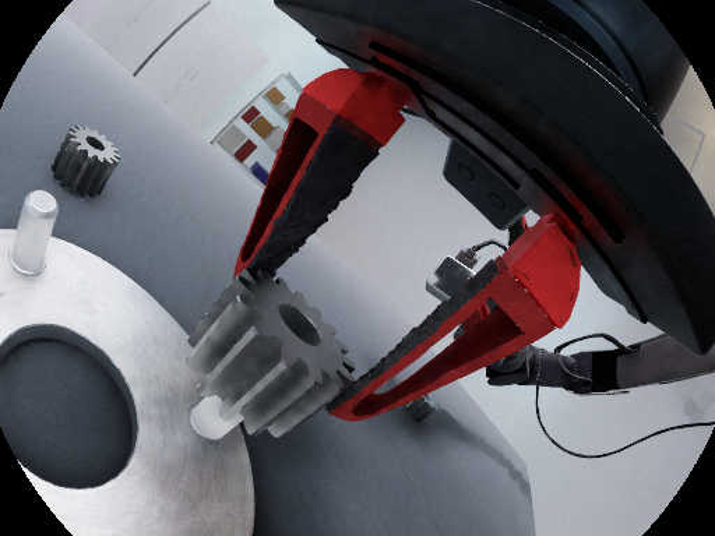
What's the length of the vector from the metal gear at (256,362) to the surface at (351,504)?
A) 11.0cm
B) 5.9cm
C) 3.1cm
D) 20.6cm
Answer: A
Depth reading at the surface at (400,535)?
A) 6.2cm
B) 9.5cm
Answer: B
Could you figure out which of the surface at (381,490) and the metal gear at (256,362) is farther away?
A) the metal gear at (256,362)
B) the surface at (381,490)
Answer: B
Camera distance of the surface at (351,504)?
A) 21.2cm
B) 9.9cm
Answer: B
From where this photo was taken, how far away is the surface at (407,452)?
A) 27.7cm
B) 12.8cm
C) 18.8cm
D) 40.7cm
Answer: C
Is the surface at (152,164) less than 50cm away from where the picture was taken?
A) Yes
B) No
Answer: A
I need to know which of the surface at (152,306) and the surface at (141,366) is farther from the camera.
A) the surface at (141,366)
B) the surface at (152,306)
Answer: B
